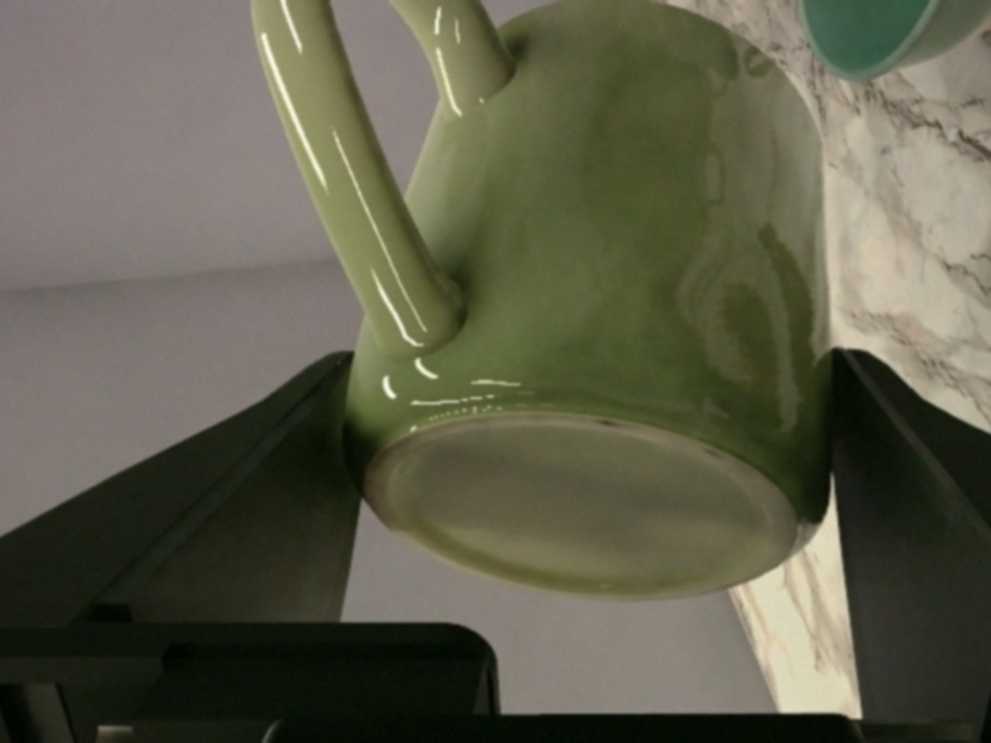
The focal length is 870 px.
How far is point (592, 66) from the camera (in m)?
0.146
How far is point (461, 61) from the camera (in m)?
0.151
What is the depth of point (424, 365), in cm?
12.2
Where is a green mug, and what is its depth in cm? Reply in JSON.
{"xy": [601, 276], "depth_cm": 12.1}
